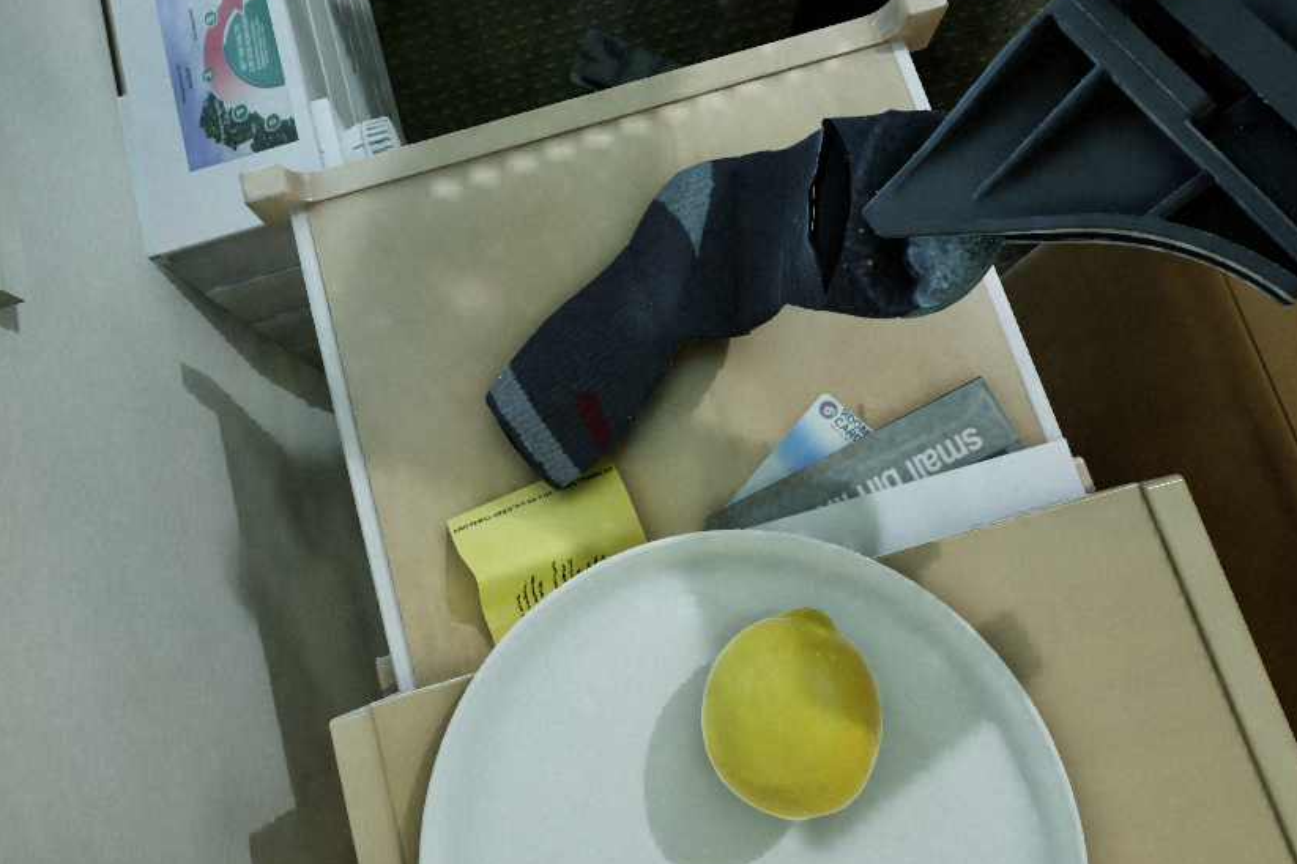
What would you say the width of the yellow lemon seen at <796, 694> is? Use centimetres. Roughly is fine. Return JSON.
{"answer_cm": 7}
